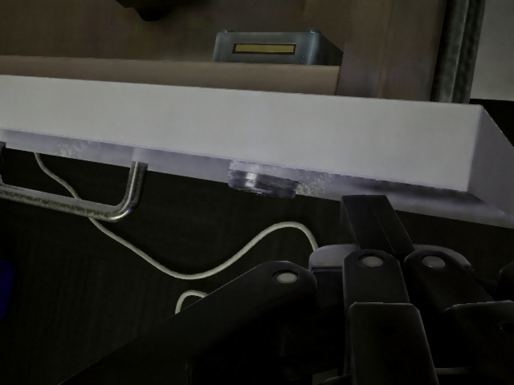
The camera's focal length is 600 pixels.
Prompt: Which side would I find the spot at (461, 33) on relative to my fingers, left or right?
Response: right

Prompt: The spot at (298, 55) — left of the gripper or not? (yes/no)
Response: yes

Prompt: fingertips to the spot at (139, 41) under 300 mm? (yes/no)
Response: yes

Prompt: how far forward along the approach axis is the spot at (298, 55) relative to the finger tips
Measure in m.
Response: 0.033 m

